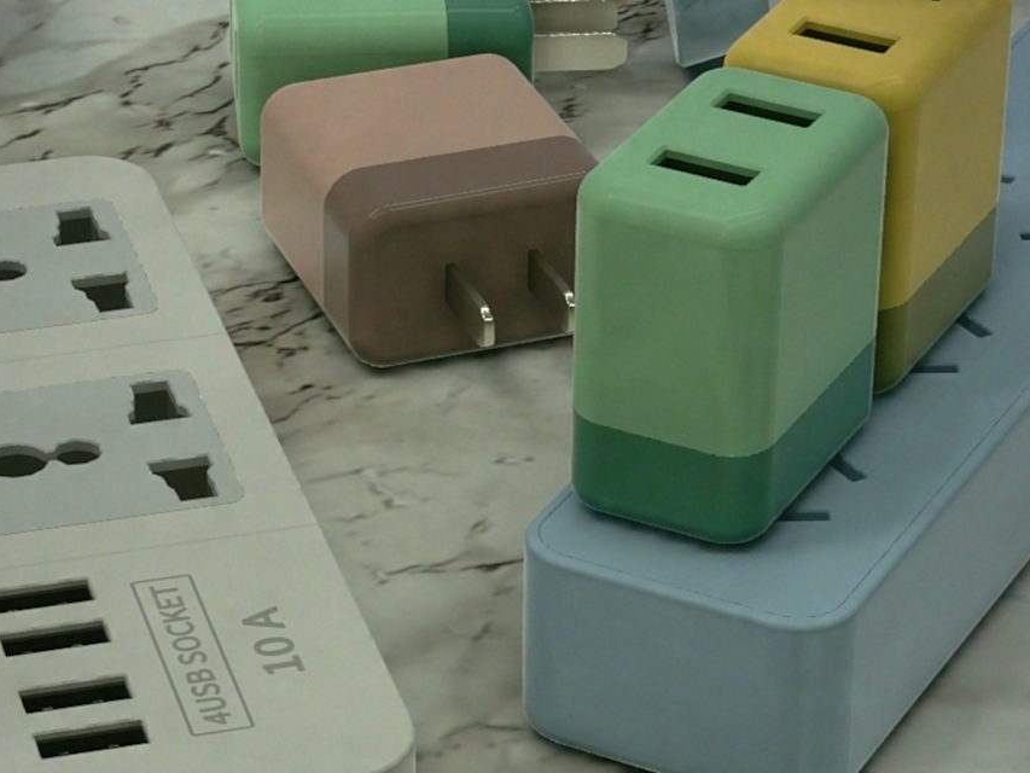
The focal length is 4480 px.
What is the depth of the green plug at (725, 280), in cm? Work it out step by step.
Actual span ≈ 6.0 cm
Endpoints: (709, 541), (739, 67)
Span in pixels = sqrt((739 - 709)^2 + (541 - 67)^2) = 475 px
Distance from the camera = focal length * actual span / span in pixels = 4480 * 6.0 / 475 = 56.6 cm
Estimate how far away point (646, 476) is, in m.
0.55
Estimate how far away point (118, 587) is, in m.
0.54
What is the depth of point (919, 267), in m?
0.58
